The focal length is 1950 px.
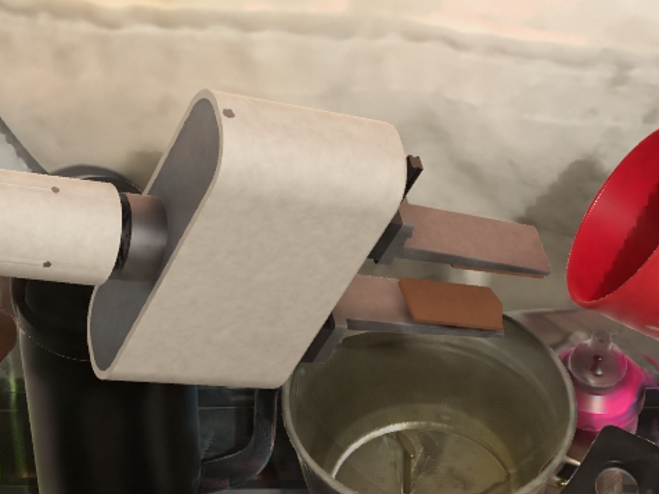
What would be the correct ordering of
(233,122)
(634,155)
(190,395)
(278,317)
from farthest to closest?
(190,395) → (634,155) → (278,317) → (233,122)

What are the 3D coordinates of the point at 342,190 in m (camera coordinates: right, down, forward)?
(0.005, -0.022, 0.770)

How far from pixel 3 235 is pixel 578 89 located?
0.45 metres

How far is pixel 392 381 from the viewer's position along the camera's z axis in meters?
1.23

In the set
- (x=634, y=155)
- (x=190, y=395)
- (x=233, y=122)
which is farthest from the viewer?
(x=190, y=395)

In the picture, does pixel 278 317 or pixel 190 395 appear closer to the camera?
pixel 278 317

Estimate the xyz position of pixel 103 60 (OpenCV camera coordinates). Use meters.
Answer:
(-0.125, -0.103, 1.075)

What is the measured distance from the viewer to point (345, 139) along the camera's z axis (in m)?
0.77

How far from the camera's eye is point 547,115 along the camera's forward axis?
109.7cm

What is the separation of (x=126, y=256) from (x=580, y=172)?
0.40 metres

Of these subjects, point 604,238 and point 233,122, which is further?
point 604,238

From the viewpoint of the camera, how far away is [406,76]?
1108 mm

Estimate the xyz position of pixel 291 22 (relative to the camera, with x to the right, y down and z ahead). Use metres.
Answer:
(-0.021, -0.123, 1.067)

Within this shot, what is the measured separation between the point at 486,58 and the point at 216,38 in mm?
153

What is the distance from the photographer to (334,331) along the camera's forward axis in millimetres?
845

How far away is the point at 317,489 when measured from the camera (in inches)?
44.38

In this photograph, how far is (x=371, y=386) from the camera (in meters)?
1.23

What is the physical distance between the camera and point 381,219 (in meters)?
0.79

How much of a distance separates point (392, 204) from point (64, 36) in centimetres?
34.8

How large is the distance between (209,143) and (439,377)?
19.93 inches

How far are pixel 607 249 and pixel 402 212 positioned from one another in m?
0.15

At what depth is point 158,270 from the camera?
789 mm

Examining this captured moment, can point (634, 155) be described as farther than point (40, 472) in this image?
No
